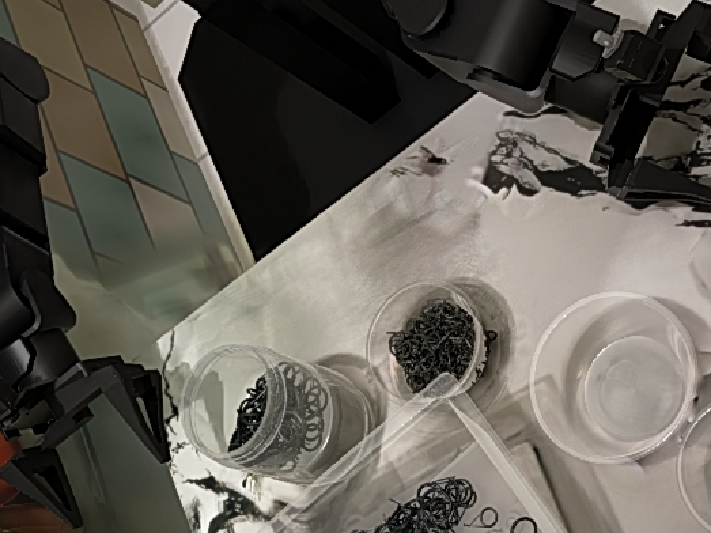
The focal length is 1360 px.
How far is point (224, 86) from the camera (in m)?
1.914
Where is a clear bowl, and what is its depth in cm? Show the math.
Location: (592, 375)
Endpoints: (613, 291), (613, 463)
Size in the image = 463 - 291 = 172 px
Actual size ≈ 12.0 cm
Depth = focal length · actual size / size in the image = 1360 · 12.0 / 172 = 94.9 cm
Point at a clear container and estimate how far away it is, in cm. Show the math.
Location: (284, 424)
Endpoints: (183, 386), (328, 434)
Size in the image = √((328 - 183)² + (434 - 386)²) = 153 px
Actual size ≈ 11.5 cm
Depth = focal length · actual size / size in the image = 1360 · 11.5 / 153 = 102.2 cm
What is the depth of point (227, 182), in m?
1.867
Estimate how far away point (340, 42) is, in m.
1.662
